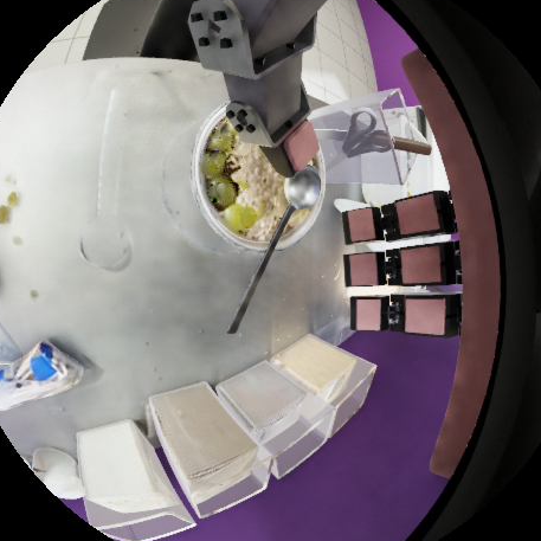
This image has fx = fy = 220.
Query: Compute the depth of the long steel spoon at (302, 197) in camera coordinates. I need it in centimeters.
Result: I'd say 17.9 centimeters.
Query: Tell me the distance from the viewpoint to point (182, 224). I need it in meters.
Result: It's about 0.193 meters away.
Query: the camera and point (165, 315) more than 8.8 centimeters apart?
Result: yes
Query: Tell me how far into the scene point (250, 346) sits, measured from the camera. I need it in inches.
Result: Around 11.2 inches.
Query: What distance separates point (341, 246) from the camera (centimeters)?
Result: 36.4 centimeters.
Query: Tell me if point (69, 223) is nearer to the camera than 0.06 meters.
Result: no
